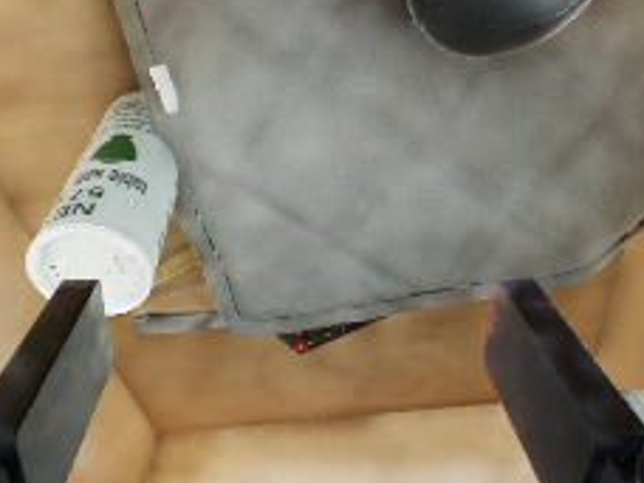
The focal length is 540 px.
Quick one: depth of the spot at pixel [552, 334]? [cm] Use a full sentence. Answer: Along the camera's viewing axis, the spot at pixel [552, 334] is 9.1 cm out.
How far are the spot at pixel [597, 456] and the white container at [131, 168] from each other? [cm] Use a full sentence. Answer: The distance separating the spot at pixel [597, 456] and the white container at [131, 168] is roughly 16.6 cm.
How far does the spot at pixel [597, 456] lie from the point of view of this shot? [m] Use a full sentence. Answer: The distance from the camera to the spot at pixel [597, 456] is 0.076 m.
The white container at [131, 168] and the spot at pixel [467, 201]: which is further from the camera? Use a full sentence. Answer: Looking at the white container at [131, 168] and the spot at pixel [467, 201], the one further back is the spot at pixel [467, 201].
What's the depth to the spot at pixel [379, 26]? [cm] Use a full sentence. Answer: The spot at pixel [379, 26] has a depth from the camera of 20.0 cm.
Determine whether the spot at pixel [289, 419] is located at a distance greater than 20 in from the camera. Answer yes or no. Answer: no
